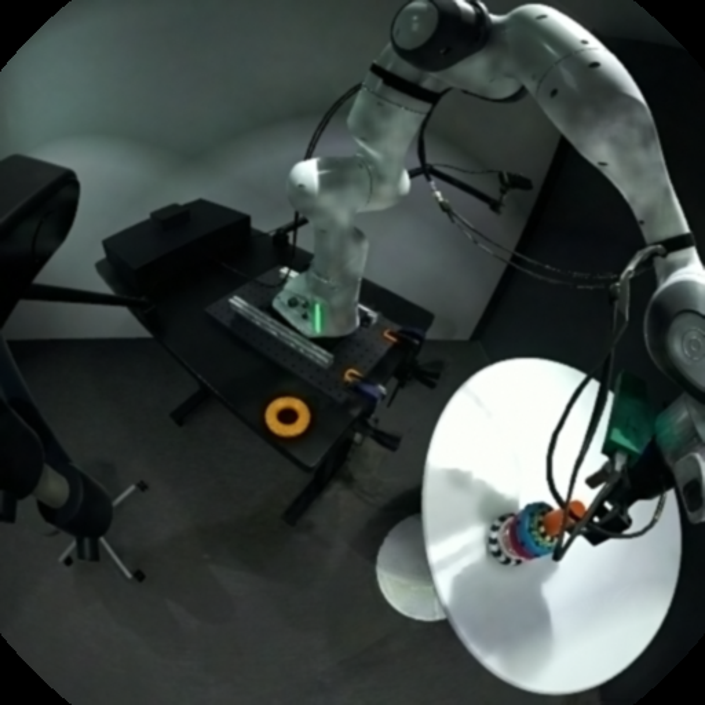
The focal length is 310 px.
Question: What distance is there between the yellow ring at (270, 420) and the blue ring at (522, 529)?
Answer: 48.7 centimetres

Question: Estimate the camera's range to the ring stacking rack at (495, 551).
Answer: 42.7 centimetres

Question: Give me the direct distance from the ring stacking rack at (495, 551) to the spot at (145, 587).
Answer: 156.2 centimetres

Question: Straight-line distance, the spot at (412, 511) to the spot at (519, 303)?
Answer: 158.4 centimetres

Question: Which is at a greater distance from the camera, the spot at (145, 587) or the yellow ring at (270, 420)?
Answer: the spot at (145, 587)

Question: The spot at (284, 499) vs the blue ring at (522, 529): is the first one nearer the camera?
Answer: no

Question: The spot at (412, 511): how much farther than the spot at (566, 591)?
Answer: 111.4 centimetres

